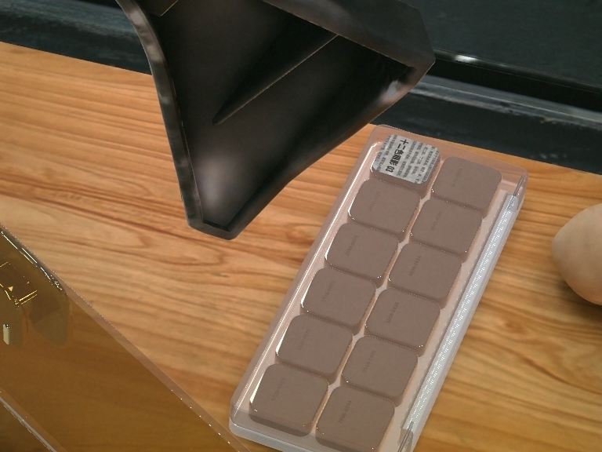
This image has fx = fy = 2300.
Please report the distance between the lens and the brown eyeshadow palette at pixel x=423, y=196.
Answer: ~72.4 cm
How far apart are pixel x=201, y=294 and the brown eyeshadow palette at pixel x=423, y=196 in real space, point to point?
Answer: ~7.7 cm
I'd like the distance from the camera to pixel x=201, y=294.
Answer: ~70.6 cm
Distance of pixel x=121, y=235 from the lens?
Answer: ~72.1 cm
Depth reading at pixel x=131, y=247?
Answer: ~71.8 cm
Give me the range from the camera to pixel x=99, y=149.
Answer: ~74.6 cm
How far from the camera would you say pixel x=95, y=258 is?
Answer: ~71.4 cm
